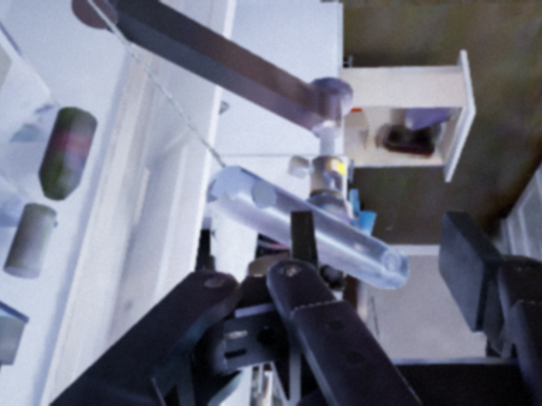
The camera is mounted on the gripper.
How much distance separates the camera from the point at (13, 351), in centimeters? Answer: 126.7 cm.
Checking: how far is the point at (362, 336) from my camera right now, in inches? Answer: 3.5 in.
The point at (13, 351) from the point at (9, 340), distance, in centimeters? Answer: About 3.1 cm.
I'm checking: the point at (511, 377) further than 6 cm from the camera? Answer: Yes
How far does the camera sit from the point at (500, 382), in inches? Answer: 3.5 in or so.
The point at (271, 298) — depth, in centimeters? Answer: The point at (271, 298) sits about 11.9 cm away.
